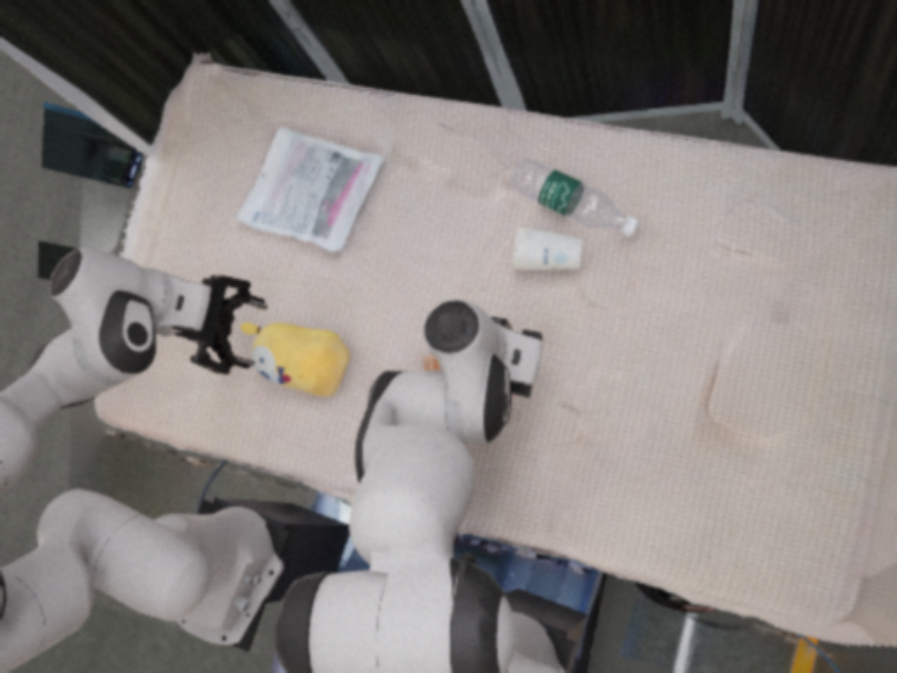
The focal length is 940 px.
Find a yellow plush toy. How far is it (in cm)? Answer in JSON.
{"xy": [298, 365], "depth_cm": 155.5}
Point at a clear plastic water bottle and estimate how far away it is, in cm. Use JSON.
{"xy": [598, 207], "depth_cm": 150.3}
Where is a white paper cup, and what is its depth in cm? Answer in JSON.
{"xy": [561, 246], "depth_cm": 150.9}
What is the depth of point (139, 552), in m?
1.22
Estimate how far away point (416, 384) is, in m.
1.18
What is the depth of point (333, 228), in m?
1.64
